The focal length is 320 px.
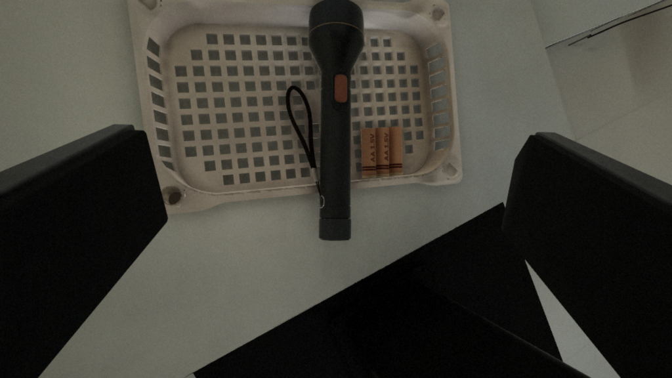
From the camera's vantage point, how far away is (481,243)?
552 mm

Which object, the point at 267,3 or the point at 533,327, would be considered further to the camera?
the point at 533,327

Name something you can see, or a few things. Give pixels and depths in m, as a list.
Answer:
- white tray (180, 19): 0.270 m
- black cylinder (331, 230): 0.263 m
- black flashlight (339, 22): 0.266 m
- orange battery (365, 138): 0.318 m

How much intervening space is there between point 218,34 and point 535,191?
29.9 cm

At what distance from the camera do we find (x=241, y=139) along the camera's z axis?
0.970 feet

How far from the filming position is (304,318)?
46.7 cm

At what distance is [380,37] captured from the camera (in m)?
0.332

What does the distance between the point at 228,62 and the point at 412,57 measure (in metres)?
0.188

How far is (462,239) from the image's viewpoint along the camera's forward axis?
0.541 m

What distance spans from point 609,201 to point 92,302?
0.083 meters

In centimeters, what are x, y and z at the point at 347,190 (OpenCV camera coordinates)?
(1.0, 0.1, 27.1)

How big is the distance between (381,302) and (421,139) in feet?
0.866

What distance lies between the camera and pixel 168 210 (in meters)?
0.253

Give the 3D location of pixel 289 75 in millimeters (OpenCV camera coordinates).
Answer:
(-45, -107, 307)

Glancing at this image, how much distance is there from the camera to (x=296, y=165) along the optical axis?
310 mm

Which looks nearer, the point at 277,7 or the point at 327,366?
the point at 277,7

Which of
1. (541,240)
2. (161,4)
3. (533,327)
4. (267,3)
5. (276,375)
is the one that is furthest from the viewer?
(533,327)

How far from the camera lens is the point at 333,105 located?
0.885 ft
